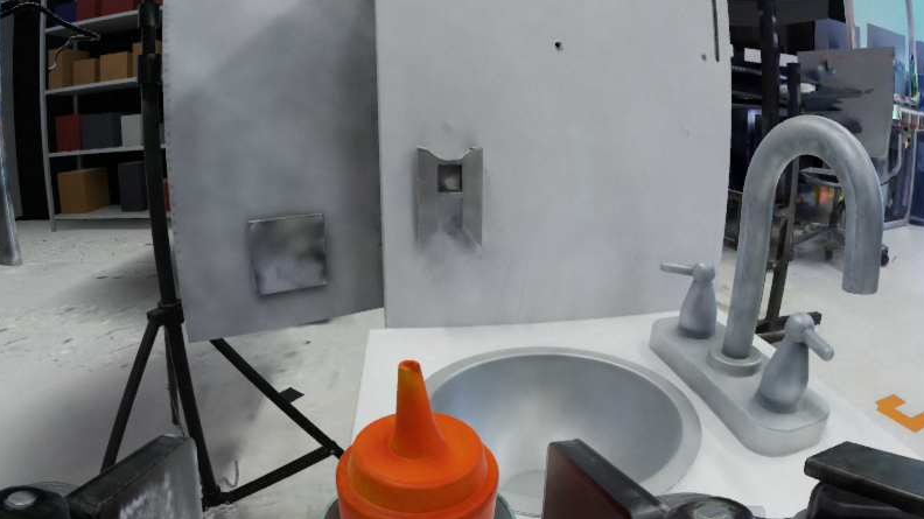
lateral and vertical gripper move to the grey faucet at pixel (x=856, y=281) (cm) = 21 right, 3 up
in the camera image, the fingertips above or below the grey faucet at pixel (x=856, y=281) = below
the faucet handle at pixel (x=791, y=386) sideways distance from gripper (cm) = 21 right
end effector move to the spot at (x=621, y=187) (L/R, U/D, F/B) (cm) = 18 right, 10 up, 25 forward
